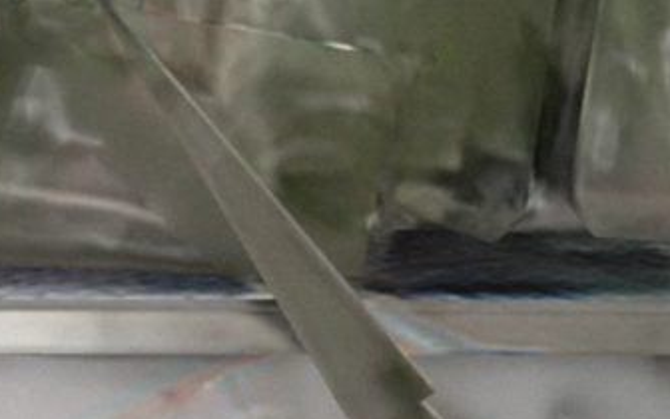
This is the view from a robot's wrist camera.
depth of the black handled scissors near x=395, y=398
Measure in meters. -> approximately 0.118 m
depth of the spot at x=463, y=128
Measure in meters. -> approximately 0.183 m
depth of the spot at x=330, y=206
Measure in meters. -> approximately 0.188 m
